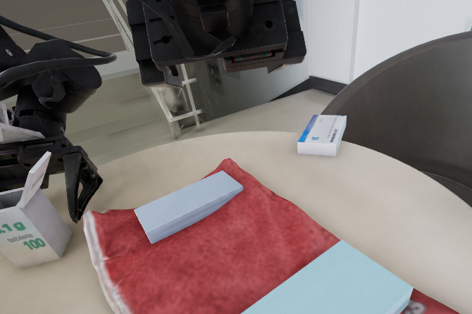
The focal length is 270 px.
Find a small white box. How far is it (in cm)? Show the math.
Location: (7, 224)
Edges: (13, 189), (63, 251)
Size in pixels = sqrt((63 - 13)^2 + (251 - 189)^2) = 80 px
Real size ≈ 8.1 cm
Depth = focal length * real size / size in pixels = 270 * 8.1 / 80 = 27.3 cm
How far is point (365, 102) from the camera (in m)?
0.891
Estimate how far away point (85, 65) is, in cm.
32.7
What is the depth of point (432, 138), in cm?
83.9
